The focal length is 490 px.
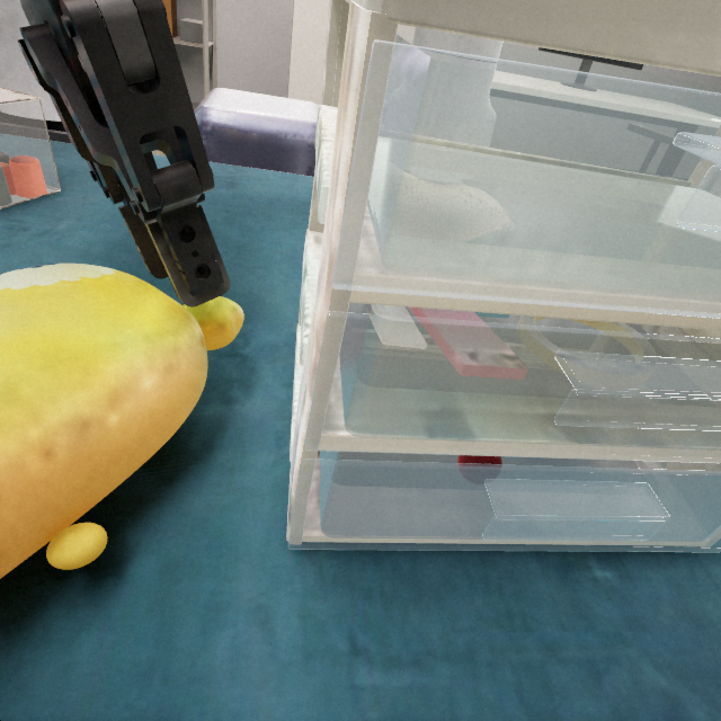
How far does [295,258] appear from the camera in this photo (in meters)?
0.42

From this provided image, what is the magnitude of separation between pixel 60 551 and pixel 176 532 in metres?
0.05

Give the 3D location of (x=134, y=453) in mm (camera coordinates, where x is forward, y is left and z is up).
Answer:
(179, 82, -34)

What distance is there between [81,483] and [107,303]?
0.07 m

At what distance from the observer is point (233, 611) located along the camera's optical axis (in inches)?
6.98

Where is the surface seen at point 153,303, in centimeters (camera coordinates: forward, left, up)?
(20.0, 8.4, 2.3)

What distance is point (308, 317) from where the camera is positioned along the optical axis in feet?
0.65

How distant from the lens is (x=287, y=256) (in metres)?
0.42

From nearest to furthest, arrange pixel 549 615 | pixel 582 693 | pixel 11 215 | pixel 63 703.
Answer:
pixel 63 703, pixel 582 693, pixel 549 615, pixel 11 215

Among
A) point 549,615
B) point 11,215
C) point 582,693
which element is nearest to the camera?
point 582,693

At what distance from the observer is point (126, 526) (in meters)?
0.20

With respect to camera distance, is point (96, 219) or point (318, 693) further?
point (96, 219)

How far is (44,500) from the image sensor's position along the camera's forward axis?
0.15m

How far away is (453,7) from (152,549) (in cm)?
19.6

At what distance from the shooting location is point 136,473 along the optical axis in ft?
0.71

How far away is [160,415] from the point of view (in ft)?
0.61

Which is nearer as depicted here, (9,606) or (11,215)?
(9,606)

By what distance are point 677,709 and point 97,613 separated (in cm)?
20.6

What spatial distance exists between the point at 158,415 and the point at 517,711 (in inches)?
6.38

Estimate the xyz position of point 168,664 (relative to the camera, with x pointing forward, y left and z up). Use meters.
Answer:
(0.161, 0.062, -0.099)

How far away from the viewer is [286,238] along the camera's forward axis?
450mm

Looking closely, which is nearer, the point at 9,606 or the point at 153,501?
the point at 9,606

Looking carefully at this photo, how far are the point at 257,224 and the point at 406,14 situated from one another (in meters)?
0.39
